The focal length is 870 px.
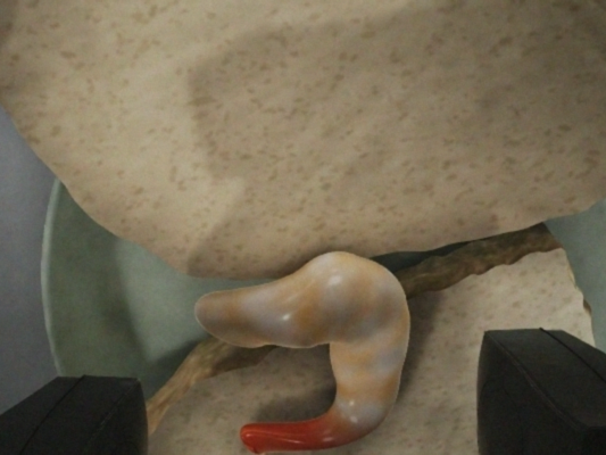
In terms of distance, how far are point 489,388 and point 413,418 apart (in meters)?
0.056

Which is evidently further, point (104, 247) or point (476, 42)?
point (104, 247)

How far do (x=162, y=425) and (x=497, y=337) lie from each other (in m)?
0.079

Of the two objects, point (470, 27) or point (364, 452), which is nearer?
point (470, 27)

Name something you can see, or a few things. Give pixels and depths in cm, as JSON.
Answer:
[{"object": "shrimp", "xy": [346, 297], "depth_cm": 15.2}]

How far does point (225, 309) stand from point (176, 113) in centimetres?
3.7

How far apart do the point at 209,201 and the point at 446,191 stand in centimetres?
4.1

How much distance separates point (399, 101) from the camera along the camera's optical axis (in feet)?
0.468

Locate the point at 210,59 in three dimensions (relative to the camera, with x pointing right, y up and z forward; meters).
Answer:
(-0.015, 0.027, 0.140)

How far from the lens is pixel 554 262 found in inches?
6.94

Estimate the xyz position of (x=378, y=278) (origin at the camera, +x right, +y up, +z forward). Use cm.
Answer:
(1.3, -0.9, 15.4)

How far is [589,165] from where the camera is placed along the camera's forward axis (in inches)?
5.81

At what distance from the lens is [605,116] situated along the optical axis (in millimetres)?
143

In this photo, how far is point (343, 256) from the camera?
15.2cm

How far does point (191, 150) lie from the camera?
0.488 ft

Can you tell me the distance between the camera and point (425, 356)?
18.1cm

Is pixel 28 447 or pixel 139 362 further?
pixel 139 362

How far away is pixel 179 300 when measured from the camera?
0.679 feet
